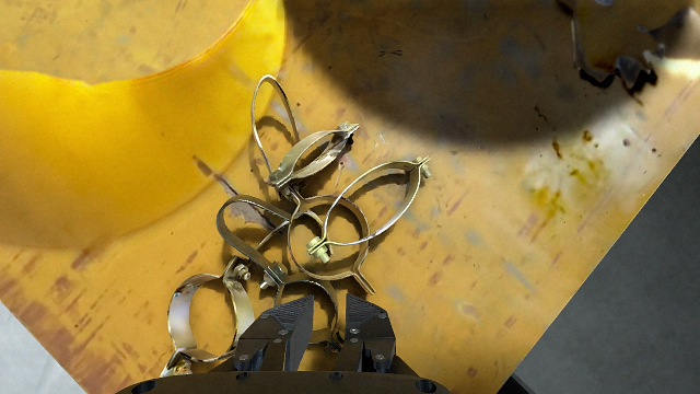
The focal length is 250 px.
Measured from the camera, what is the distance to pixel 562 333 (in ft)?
3.567

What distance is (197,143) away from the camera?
0.774ft

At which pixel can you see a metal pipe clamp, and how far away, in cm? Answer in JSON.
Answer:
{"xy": [272, 277], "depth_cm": 19.8}

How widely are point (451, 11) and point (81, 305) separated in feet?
1.454

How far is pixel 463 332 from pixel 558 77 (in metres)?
0.256

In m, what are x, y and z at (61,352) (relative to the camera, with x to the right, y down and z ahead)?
(-0.253, 0.137, 0.218)

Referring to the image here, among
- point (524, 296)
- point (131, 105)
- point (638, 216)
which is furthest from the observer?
point (638, 216)

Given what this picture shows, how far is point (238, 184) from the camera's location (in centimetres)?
23.2

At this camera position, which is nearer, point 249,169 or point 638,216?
point 249,169

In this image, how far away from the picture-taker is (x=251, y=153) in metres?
0.235

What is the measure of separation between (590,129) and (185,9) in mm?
412

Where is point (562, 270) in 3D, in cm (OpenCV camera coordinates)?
(19.0, 6.6, 22.2)

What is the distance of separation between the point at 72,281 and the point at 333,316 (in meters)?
0.237

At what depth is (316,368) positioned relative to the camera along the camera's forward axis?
215 mm

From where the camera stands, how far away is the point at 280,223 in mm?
228

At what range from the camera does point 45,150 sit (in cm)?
23.7

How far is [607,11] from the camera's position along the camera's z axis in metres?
0.246

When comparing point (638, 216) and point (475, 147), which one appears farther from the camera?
point (638, 216)
